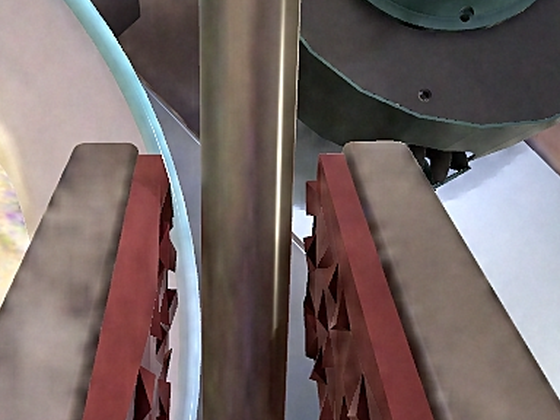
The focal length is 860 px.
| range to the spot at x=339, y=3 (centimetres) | 82.8 |
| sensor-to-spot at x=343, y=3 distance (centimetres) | 82.9 |
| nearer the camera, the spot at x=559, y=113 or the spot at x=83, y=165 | spot at x=83, y=165 |
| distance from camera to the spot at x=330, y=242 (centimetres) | 6.1 |
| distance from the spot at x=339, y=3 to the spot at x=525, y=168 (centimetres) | 39.9 |
